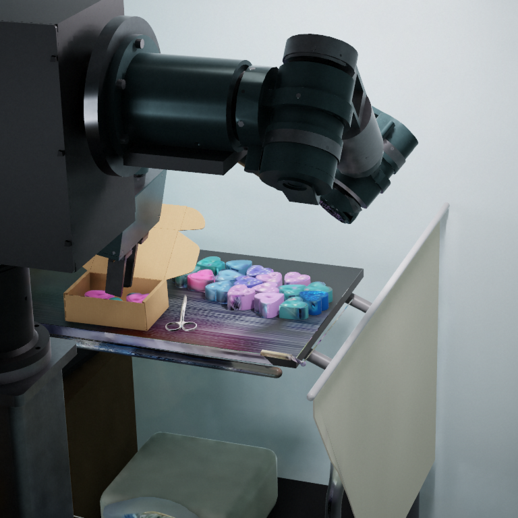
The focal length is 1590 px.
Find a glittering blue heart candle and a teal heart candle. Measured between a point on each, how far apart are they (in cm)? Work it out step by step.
Glittering blue heart candle: pixel (313, 301), depth ≈ 226.8 cm
Teal heart candle: pixel (292, 308), depth ≈ 225.9 cm
Offset in the image plane ≈ 3.2 cm
Depth offset = 226.8 - 225.9 = 0.9 cm
Straight-line distance = √(offset in the image plane² + depth offset²) = √(3.2² + 0.9²) = 3.3 cm
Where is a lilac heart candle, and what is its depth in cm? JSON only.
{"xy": [268, 307], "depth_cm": 226.3}
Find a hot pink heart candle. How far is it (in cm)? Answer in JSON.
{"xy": [197, 279], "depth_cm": 235.6}
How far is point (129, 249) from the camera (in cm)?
215.8
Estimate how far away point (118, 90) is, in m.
1.596
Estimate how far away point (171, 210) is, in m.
2.353
